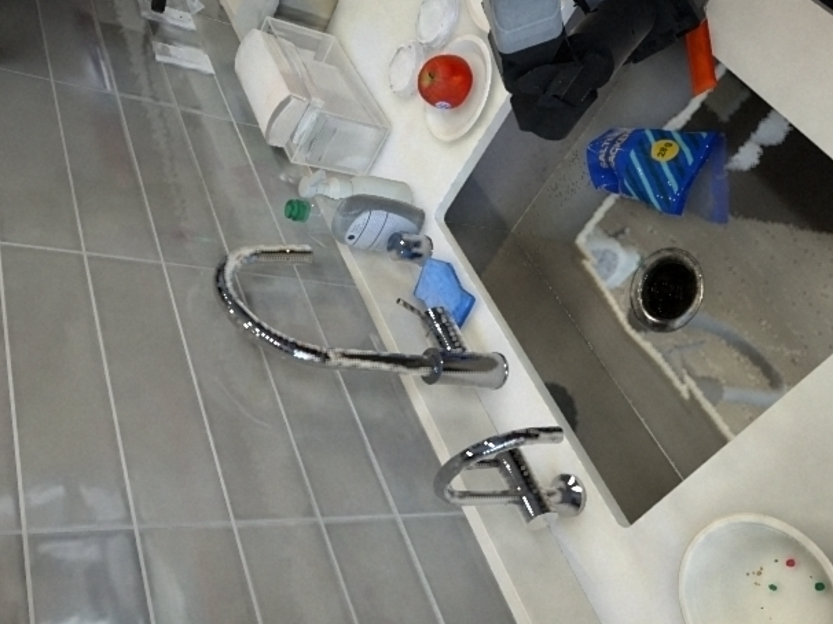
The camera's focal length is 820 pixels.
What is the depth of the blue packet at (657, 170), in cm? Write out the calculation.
Physical size ≈ 15.1 cm
Edge pixels: (588, 167), (697, 173)
Apparent size = √((697 - 588)² + (173 - 167)²) = 109 px
Distance from the camera = focal length × physical size / apparent size = 820 × 15.1 / 109 = 113.6 cm
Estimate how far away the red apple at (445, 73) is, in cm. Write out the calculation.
Physical size ≈ 7.6 cm
Edge pixels: (445, 53), (445, 109)
Apparent size = 109 - 53 = 56 px
Distance from the camera = focal length × physical size / apparent size = 820 × 7.6 / 56 = 111.3 cm
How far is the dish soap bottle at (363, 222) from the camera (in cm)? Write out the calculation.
Physical size ≈ 8.1 cm
Edge pixels: (360, 247), (368, 195)
Apparent size = √((368 - 360)² + (247 - 195)²) = 53 px
Distance from the camera = focal length × physical size / apparent size = 820 × 8.1 / 53 = 125.3 cm
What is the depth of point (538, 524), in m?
0.933
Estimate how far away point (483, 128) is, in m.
1.163
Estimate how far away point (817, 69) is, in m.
0.759
